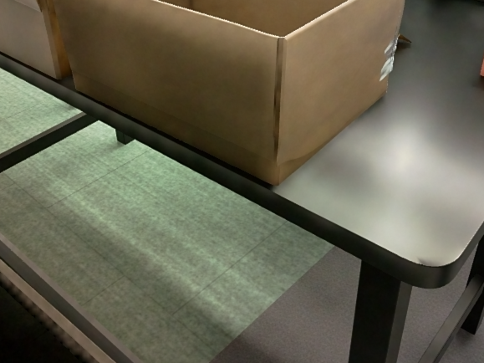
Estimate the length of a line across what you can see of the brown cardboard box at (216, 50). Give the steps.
Actual size ≈ 35.5 cm
Edge pixels: (57, 19), (387, 85)
Apparent size = √((387 - 57)² + (85 - 19)²) = 337 px
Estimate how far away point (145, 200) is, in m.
1.49
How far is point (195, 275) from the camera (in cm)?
126.6
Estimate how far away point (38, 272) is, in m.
1.19
